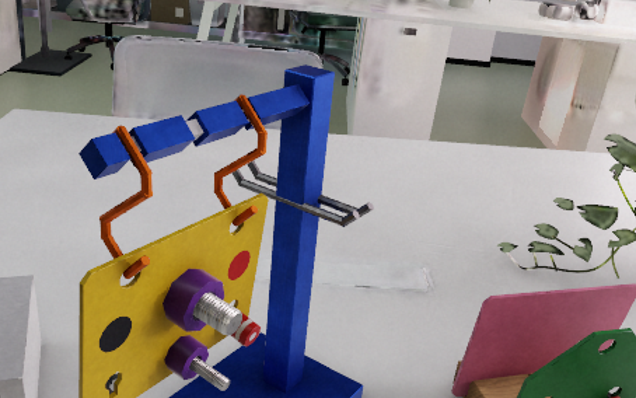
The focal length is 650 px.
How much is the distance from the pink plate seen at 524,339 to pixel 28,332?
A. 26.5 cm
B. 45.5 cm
B. 45.5 cm
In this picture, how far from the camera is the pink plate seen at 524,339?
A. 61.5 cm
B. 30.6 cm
A. 61.5 cm
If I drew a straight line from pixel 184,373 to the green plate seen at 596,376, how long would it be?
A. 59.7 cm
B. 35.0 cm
B. 35.0 cm
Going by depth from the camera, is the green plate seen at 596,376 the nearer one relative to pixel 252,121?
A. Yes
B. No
B. No
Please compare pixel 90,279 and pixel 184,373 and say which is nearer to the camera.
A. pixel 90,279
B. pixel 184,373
A. pixel 90,279
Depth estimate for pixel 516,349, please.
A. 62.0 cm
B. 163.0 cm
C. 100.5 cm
A. 62.0 cm
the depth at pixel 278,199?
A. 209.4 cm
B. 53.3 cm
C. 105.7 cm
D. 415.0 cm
B. 53.3 cm
